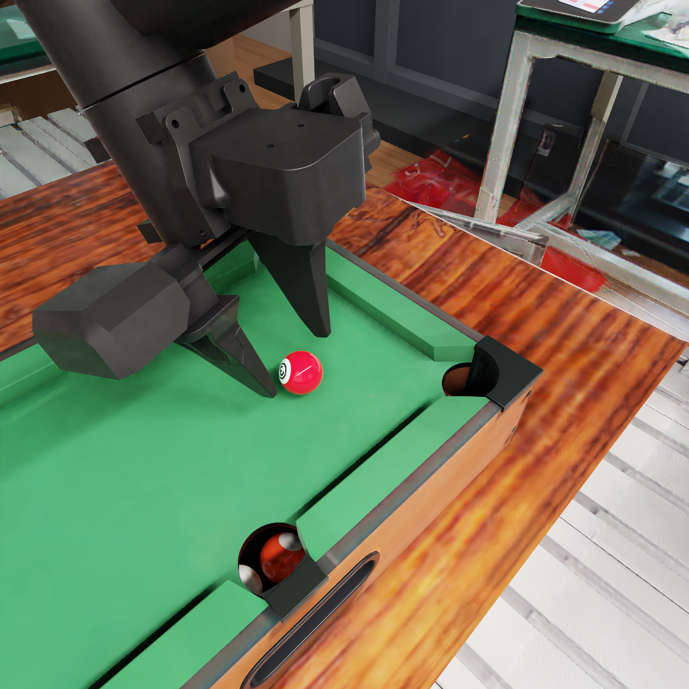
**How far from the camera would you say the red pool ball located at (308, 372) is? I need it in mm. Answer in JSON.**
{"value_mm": 289}

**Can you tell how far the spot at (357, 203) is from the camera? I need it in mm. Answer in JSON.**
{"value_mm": 214}

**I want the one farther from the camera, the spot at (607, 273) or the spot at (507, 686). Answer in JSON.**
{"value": "spot at (607, 273)"}

